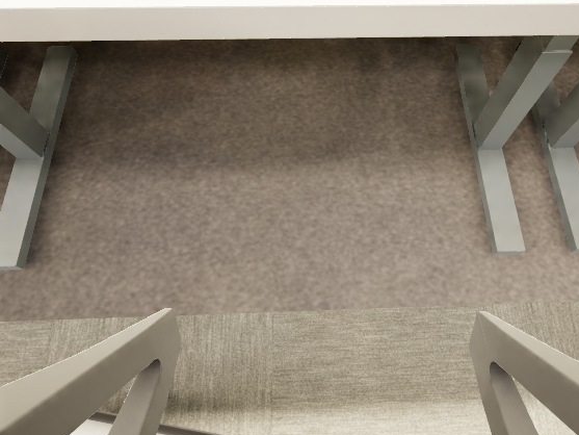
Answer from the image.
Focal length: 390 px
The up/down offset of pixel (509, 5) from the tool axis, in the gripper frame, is 0.09 m up.
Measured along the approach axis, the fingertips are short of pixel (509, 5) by 0.20 m.
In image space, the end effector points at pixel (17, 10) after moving up.
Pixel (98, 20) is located 0.26 m from the end effector's fingertips.
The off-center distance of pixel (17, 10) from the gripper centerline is 0.19 m to the left.
